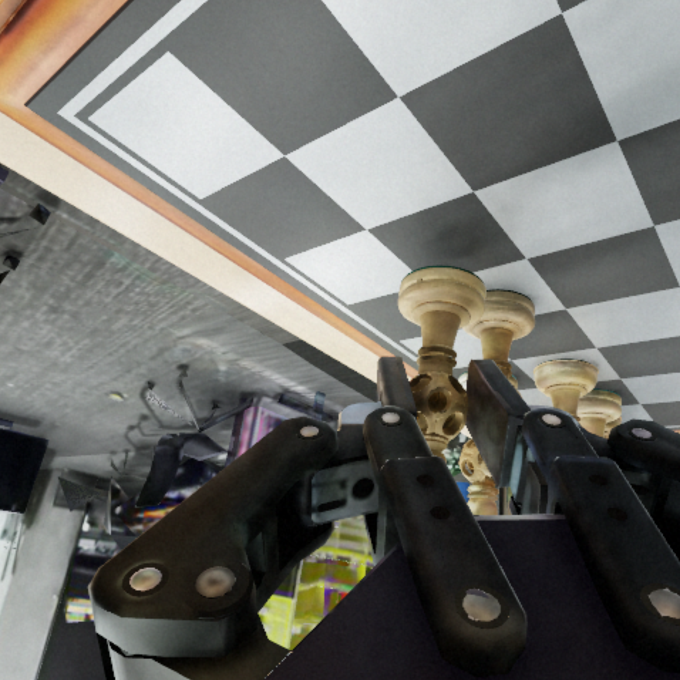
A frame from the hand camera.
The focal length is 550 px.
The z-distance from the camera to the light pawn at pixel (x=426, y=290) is 6.7 in.
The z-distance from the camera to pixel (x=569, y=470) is 3.9 in.
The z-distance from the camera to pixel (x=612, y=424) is 12.2 in.
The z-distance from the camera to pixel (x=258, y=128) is 6.1 in.
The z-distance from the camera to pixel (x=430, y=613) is 2.8 in.
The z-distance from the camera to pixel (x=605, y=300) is 8.2 in.
